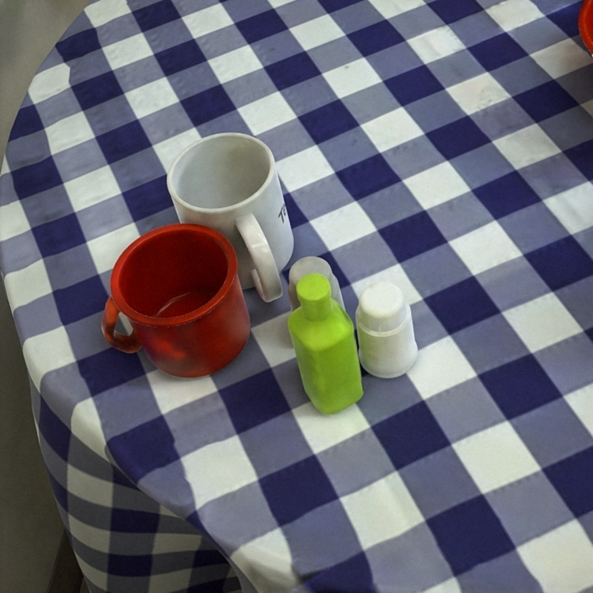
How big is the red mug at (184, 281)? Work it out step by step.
Real size ≈ 11.4 cm
Endpoints: (166, 373), (196, 224)
Size in pixels = sqrt((196 - 166)^2 + (373 - 224)^2) = 152 px
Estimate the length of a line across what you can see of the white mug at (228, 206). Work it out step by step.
Real size ≈ 12.2 cm
Endpoints: (211, 135), (248, 287)
Size in pixels = sqrt((248 - 211)^2 + (287 - 135)^2) = 156 px
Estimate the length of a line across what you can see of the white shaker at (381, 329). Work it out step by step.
Real size ≈ 3.9 cm
Endpoints: (357, 332), (412, 327)
Size in pixels = sqrt((412 - 357)^2 + (332 - 327)^2) = 55 px
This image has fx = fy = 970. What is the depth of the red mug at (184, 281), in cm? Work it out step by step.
Depth = focal length * real size / size in pixels = 970 * 11.4 / 152 = 72.8 cm
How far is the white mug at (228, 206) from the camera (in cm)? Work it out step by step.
Depth = focal length * real size / size in pixels = 970 * 12.2 / 156 = 75.9 cm
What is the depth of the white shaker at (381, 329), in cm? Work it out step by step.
Depth = focal length * real size / size in pixels = 970 * 3.9 / 55 = 68.8 cm
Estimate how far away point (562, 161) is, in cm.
80.8
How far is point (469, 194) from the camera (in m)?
0.801
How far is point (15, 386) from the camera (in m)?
1.240
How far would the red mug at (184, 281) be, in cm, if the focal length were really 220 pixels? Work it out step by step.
Depth = focal length * real size / size in pixels = 220 * 11.4 / 152 = 16.5 cm
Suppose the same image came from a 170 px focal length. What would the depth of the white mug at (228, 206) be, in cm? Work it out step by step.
Depth = focal length * real size / size in pixels = 170 * 12.2 / 156 = 13.3 cm
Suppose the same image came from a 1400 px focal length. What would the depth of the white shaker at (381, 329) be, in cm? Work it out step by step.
Depth = focal length * real size / size in pixels = 1400 * 3.9 / 55 = 99.3 cm
